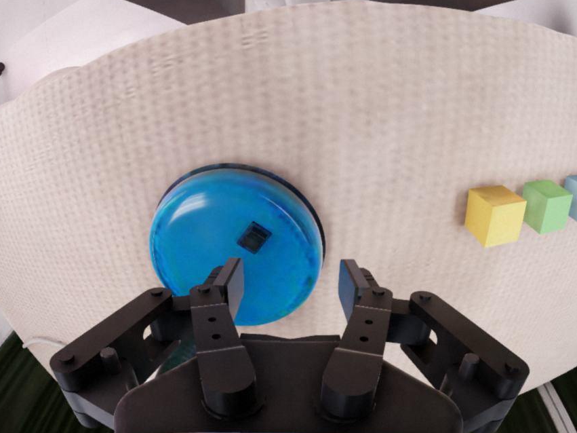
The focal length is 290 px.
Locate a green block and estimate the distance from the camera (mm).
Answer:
(540,196), 175 mm

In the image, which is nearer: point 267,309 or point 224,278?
point 224,278

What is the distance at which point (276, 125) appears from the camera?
0.187 metres

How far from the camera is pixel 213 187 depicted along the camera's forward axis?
7.13 inches

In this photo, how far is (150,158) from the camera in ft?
0.651

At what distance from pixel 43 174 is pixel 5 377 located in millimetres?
610

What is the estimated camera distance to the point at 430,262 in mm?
232

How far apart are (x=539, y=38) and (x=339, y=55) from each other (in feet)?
0.575

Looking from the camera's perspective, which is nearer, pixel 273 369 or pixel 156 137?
pixel 273 369

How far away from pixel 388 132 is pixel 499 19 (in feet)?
0.431

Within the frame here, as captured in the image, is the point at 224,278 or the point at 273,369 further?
the point at 224,278

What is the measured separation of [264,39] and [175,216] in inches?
5.19

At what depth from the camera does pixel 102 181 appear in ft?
0.681

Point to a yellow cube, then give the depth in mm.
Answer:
[484, 205], 180 mm

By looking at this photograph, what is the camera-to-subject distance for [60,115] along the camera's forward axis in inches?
7.14

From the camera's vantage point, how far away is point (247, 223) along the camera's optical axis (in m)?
0.191

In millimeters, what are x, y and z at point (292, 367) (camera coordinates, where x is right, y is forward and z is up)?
(1, 69, -40)

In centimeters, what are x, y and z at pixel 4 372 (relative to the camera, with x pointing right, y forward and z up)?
(-65.5, 37.1, -36.9)

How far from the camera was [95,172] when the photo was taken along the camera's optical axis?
20.4cm
